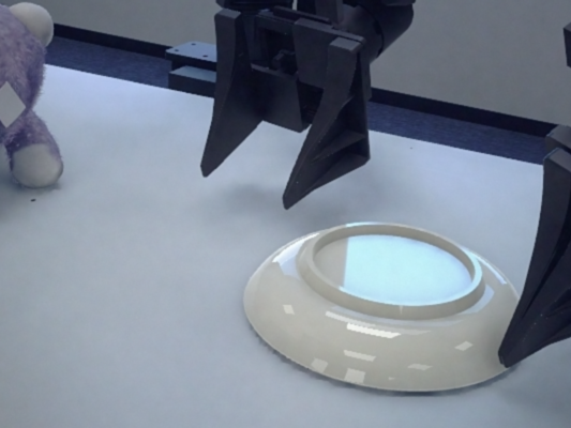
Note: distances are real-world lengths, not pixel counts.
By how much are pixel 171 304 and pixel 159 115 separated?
0.368 metres

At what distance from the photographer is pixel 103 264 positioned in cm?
59.7

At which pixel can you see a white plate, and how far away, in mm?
[319,300], 518 mm

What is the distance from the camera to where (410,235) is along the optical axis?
599 millimetres

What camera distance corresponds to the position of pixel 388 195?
739mm

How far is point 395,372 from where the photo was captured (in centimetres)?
48.4

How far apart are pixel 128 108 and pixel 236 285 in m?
0.371

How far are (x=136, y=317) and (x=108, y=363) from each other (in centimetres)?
5.0

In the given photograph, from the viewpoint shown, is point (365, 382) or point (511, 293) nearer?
point (365, 382)

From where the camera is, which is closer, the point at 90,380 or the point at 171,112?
the point at 90,380

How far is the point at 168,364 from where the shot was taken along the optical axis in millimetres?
497

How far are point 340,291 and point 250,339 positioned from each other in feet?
0.204

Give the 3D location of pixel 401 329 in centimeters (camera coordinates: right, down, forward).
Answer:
(6.6, 6.5, 49.6)

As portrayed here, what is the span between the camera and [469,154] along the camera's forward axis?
0.843m

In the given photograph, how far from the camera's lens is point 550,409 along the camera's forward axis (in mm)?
482

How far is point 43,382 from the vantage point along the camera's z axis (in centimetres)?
47.4

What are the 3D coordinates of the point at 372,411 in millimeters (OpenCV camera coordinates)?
(47, 106, 470)

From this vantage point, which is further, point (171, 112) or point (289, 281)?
point (171, 112)
